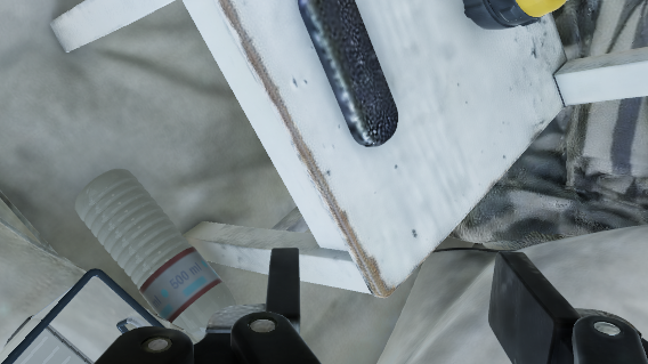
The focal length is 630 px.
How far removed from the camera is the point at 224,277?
65.9cm

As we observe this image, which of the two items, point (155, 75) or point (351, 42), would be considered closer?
point (351, 42)

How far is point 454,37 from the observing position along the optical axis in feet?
1.53

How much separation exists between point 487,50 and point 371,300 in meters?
0.41

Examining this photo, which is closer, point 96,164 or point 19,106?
point 19,106

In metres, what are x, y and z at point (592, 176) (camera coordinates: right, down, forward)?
(0.275, -0.006, 0.650)

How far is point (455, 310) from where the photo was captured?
1.974 feet

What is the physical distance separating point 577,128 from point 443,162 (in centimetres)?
26.7

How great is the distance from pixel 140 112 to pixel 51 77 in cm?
8.2

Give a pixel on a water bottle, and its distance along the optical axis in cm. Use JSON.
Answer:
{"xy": [180, 290], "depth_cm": 53.3}

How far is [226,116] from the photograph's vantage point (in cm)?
64.6

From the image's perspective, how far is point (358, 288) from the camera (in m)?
0.44

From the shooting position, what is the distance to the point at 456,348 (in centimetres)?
52.7

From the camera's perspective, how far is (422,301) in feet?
2.37

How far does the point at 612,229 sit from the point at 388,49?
0.31m

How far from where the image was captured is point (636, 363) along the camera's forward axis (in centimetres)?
11.0

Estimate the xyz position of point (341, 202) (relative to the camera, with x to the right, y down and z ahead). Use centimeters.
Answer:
(1.1, 1.3, 40.1)

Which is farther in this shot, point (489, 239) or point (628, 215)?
point (489, 239)
